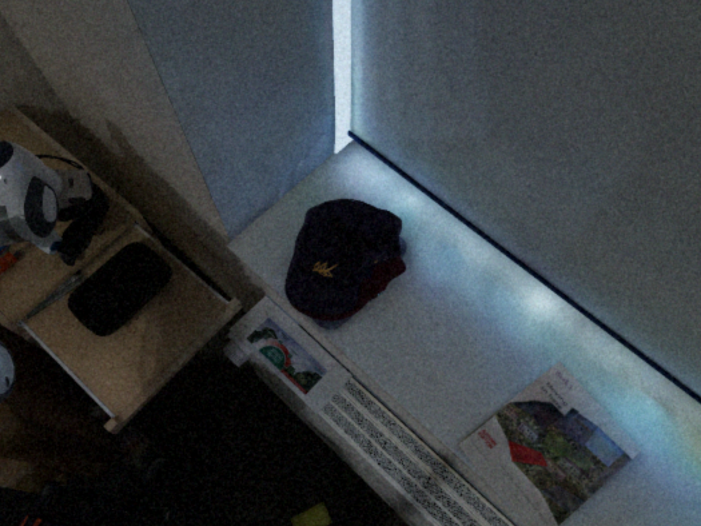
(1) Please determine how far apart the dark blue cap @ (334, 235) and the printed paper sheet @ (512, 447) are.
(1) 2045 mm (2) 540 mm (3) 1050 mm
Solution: (2) 540 mm
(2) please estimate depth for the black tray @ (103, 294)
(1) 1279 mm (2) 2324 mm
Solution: (1) 1279 mm
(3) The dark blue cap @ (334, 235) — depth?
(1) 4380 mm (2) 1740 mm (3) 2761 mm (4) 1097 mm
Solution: (4) 1097 mm
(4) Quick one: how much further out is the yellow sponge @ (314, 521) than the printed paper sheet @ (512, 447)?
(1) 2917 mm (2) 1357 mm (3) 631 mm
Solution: (3) 631 mm
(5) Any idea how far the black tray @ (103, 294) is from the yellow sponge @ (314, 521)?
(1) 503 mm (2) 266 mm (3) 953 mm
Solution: (3) 953 mm
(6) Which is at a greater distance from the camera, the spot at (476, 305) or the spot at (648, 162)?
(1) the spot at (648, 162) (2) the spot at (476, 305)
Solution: (2) the spot at (476, 305)
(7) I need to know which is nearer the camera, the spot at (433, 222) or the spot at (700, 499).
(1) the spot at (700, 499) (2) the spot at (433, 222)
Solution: (1) the spot at (700, 499)
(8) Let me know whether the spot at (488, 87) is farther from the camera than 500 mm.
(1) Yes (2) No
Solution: (1) Yes
